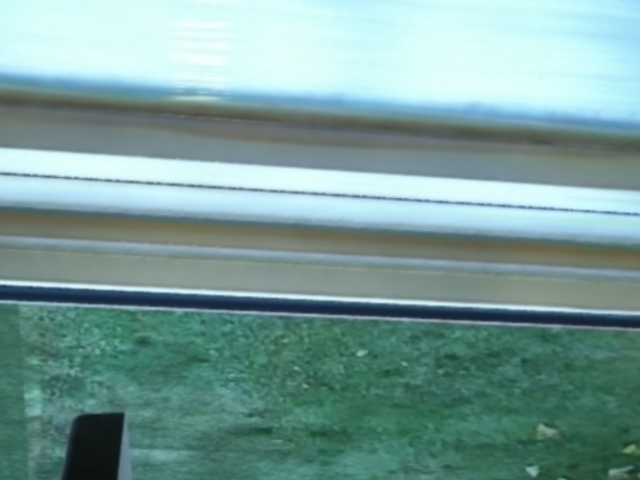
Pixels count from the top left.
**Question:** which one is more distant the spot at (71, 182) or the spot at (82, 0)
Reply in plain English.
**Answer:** Measured from the camera, the farther of the spot at (71, 182) and the spot at (82, 0) is the spot at (71, 182).

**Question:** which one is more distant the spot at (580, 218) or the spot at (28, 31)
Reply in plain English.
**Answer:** Measured from the camera, the farther of the spot at (580, 218) and the spot at (28, 31) is the spot at (580, 218).

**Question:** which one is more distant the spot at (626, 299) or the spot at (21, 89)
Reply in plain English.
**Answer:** Measured from the camera, the farther of the spot at (626, 299) and the spot at (21, 89) is the spot at (626, 299).

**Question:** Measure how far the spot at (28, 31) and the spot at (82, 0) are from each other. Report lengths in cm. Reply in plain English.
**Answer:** Straight-line distance, the spot at (28, 31) to the spot at (82, 0): 2.5 centimetres.

